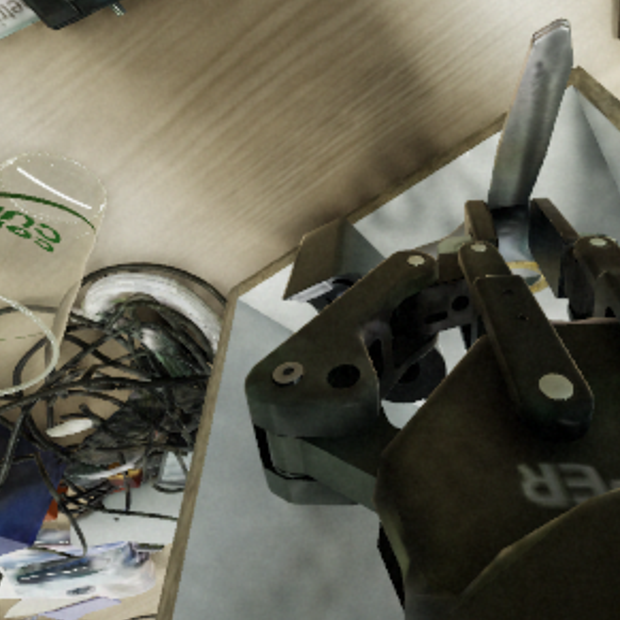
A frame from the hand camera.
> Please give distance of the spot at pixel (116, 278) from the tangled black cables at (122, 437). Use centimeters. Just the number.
17.6
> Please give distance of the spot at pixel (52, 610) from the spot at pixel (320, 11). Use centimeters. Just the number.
105.8
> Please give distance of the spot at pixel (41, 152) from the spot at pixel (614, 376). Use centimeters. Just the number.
32.9
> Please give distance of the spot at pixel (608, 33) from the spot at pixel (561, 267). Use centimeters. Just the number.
20.6
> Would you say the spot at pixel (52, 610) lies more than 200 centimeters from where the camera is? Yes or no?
no
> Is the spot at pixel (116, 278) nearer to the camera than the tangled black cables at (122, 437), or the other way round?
spot at pixel (116, 278)
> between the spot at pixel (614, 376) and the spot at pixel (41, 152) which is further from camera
spot at pixel (41, 152)
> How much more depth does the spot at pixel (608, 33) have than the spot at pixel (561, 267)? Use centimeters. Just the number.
8.4
